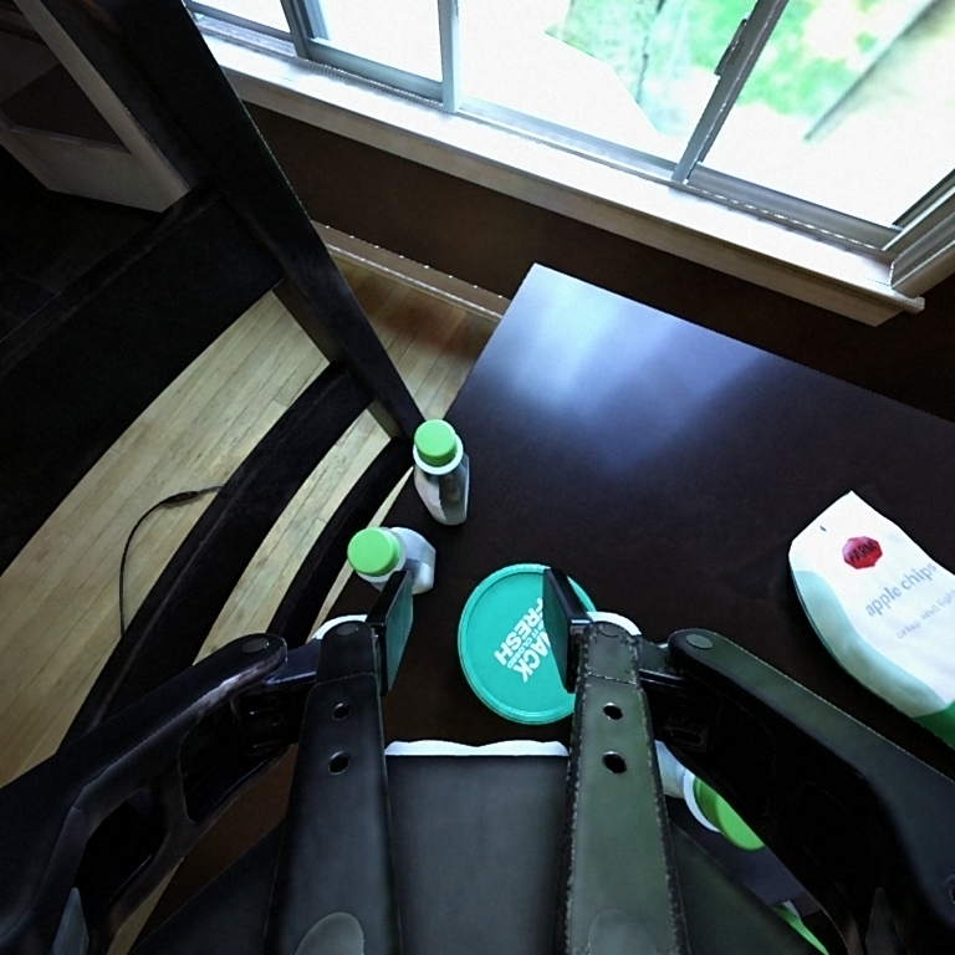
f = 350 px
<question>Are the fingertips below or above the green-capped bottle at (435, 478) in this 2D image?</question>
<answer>In the 2D image, the fingertips are below the green-capped bottle at (435, 478).</answer>
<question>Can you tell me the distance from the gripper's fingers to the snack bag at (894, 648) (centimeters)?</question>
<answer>Looks like 40.9 centimeters.</answer>
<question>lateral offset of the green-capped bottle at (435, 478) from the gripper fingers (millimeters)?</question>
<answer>Something like 29 millimeters left.</answer>
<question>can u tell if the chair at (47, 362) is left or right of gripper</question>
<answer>The answer is left.</answer>
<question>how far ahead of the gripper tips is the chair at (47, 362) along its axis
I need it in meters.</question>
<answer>Around 0.031 meters to go.</answer>
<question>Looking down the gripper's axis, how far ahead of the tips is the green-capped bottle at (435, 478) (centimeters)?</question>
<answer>Looks like 11.2 centimeters.</answer>
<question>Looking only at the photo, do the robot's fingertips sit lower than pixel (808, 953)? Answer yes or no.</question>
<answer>No.</answer>
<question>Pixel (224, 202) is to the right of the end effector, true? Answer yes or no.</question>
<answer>no</answer>
